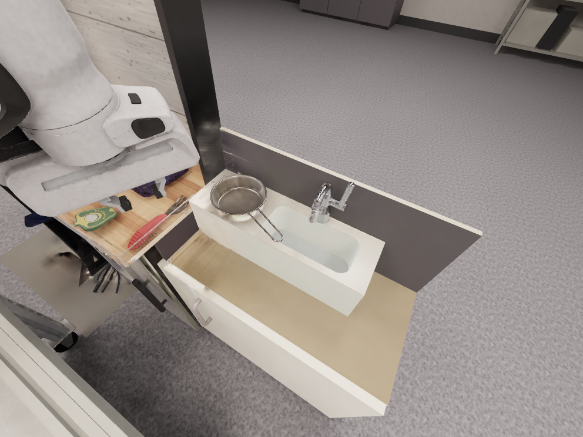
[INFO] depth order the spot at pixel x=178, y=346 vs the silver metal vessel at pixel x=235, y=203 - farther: spot at pixel x=178, y=346
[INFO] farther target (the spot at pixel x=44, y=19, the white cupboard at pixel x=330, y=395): white cupboard at pixel x=330, y=395
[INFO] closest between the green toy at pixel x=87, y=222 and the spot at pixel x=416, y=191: green toy at pixel x=87, y=222
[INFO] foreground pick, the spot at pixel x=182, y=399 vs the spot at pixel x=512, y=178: spot at pixel x=182, y=399
